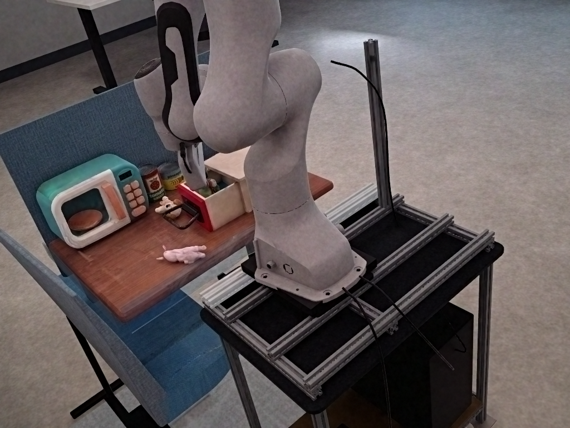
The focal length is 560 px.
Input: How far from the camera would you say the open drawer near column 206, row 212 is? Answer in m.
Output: 1.23 m
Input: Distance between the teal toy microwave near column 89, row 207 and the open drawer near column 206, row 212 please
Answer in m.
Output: 0.28 m
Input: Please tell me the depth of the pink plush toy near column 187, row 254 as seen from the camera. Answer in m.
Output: 1.17 m
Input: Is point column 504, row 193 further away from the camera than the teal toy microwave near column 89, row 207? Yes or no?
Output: yes
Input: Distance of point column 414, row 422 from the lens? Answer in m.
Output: 1.27 m
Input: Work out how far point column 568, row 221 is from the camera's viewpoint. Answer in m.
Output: 2.10 m
